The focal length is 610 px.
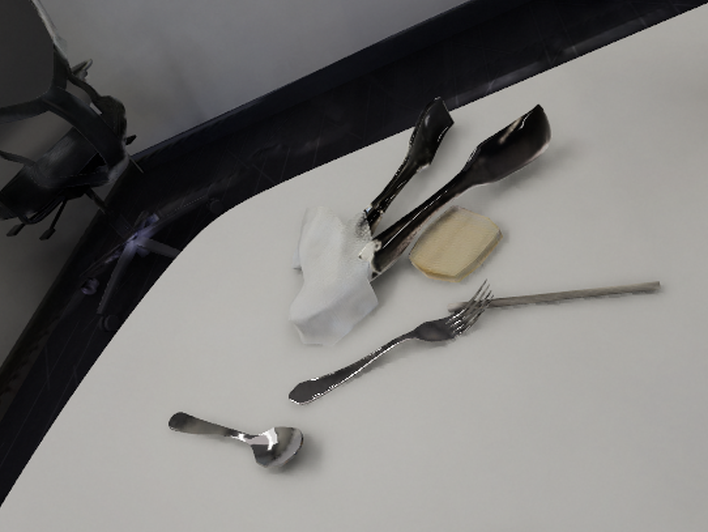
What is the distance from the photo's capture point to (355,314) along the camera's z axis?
1.703ft

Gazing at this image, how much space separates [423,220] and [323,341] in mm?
138

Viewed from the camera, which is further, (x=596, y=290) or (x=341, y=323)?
(x=341, y=323)

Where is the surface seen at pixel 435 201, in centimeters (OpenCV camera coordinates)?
(7.2, -5.7, 53.8)

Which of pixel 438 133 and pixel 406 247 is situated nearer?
pixel 406 247

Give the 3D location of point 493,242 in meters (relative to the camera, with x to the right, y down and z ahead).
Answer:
(0.115, -0.019, 0.502)

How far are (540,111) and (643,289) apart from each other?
19.6cm

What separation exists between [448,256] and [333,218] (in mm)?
124

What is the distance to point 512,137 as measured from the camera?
0.526m

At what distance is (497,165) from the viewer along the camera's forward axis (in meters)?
0.534

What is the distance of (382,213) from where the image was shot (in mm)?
597

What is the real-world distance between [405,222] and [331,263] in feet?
0.244

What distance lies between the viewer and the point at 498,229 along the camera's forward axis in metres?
0.505

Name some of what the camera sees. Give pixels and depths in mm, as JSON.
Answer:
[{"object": "crumpled white paper", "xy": [319, 298], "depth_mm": 516}, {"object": "yellow sponge", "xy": [436, 254], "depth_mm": 519}, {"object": "spoon", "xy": [267, 448], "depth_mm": 467}, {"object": "thin rod", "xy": [656, 284], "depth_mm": 403}, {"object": "fork", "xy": [310, 395], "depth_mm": 485}]

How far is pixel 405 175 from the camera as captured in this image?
0.616 metres

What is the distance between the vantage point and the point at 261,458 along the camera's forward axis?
46.1cm

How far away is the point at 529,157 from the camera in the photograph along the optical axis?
1.766ft

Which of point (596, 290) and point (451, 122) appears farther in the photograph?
point (451, 122)
